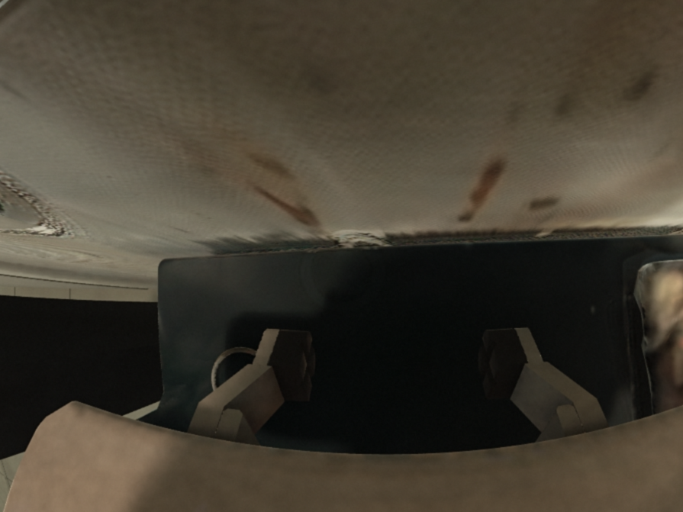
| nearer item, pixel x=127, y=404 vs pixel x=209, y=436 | pixel x=209, y=436 |
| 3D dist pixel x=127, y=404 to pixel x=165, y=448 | 555 mm |
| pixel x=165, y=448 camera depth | 64 mm |
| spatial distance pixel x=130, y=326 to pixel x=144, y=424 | 539 mm |
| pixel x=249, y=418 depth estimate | 93 mm |
